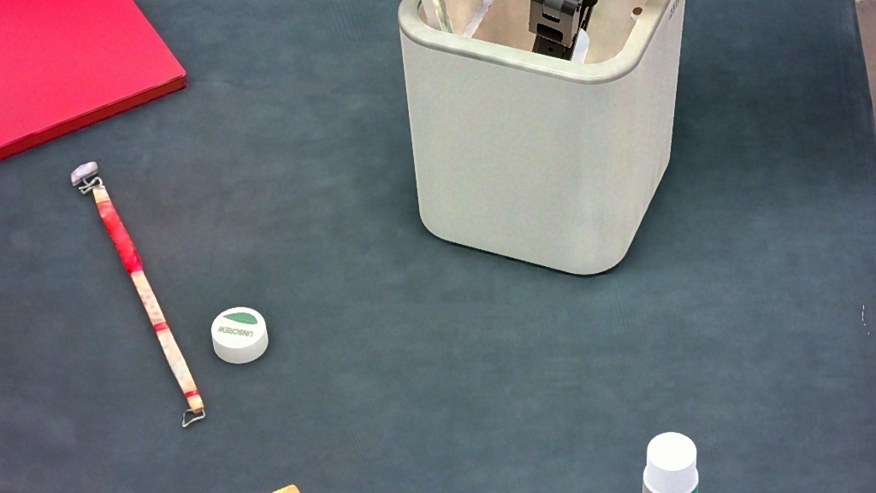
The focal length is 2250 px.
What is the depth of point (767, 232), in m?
1.32
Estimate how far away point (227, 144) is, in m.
1.39
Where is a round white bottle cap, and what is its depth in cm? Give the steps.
Pixel: (236, 335)
Opposite edges: (235, 308), (243, 362)
Size in the image = sqrt((243 - 235)^2 + (362 - 308)^2) = 55 px
Real size ≈ 3.3 cm
Distance from the camera = focal length * real size / size in the image = 2250 * 3.3 / 55 = 135.0 cm
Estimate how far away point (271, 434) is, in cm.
123.0
